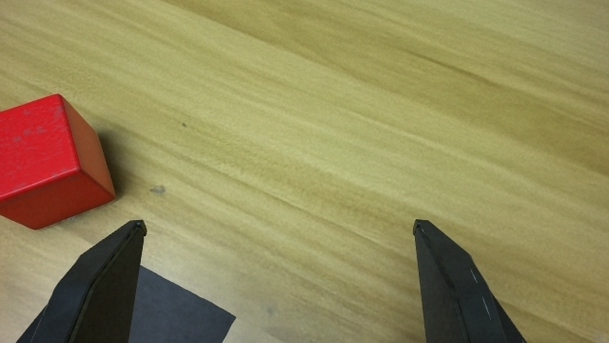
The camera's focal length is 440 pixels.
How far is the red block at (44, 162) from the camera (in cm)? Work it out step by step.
Actual size: about 5.5 cm
Endpoints: (25, 103), (64, 220)
Apparent size = sqrt((64 - 25)^2 + (220 - 103)^2) = 123 px
Distance from the camera = focal length * actual size / apparent size = 440 * 5.5 / 123 = 19.7 cm
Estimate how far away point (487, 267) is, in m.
0.207
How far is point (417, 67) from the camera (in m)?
0.248
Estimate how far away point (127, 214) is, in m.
0.215
